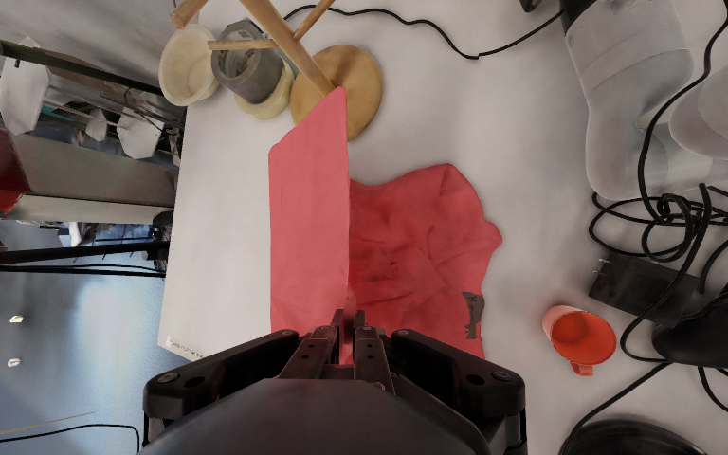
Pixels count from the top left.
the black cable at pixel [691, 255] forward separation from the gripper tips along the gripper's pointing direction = 3.6 centimetres
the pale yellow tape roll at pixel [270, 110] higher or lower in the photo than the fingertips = higher
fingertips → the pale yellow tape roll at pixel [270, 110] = 40.0 centimetres
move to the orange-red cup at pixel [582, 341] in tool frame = 26.9 centimetres to the right / 6.2 centimetres down / 11.7 centimetres forward
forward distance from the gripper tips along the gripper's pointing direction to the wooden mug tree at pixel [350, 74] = 19.5 centimetres
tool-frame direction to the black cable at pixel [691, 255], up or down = up
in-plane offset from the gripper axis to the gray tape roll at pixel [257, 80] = 16.0 centimetres to the left / 31.2 centimetres up
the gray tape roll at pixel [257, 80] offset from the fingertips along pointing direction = 19.5 centimetres
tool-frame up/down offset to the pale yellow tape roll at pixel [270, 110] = 28.5 centimetres up
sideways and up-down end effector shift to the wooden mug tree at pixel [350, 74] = 1.3 centimetres to the left / 32.1 centimetres up
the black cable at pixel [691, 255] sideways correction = 29.5 centimetres to the right
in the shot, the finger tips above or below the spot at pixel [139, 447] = above
